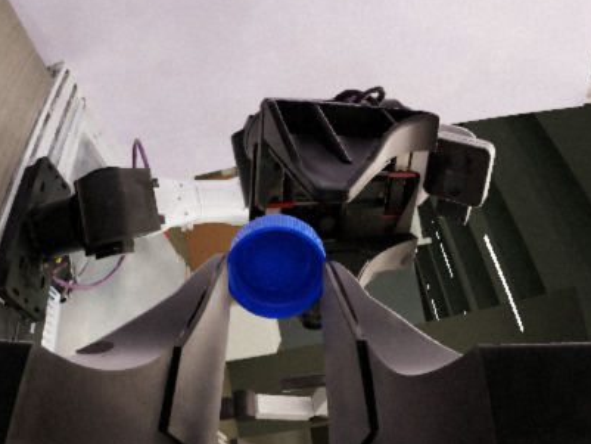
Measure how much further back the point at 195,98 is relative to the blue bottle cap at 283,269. ~0.592 m
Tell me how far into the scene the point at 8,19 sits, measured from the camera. ~0.498 m
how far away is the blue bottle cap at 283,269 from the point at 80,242 ~0.379 m
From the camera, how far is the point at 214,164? ~0.859 m
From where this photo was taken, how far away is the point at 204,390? ~0.099 m
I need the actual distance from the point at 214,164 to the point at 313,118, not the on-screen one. ~0.650 m
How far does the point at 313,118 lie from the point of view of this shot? ~0.231 m
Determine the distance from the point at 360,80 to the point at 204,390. ~0.723 m
